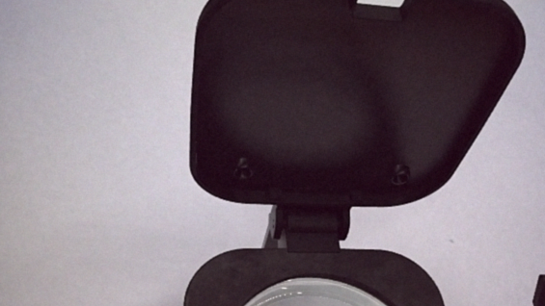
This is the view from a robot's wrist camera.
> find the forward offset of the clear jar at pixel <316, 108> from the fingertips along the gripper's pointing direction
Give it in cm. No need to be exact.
about 7 cm
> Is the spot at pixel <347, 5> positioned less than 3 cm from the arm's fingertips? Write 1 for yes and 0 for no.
0
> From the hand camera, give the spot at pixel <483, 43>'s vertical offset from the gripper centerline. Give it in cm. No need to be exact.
2 cm up
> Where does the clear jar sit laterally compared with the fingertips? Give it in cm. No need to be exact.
1 cm right
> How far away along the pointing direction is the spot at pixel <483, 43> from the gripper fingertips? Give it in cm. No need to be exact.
about 6 cm
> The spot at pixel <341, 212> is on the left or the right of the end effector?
right
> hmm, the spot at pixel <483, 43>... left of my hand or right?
right
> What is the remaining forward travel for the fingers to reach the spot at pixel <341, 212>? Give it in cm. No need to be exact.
about 8 cm
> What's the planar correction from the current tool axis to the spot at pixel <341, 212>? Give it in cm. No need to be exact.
2 cm right and 4 cm down
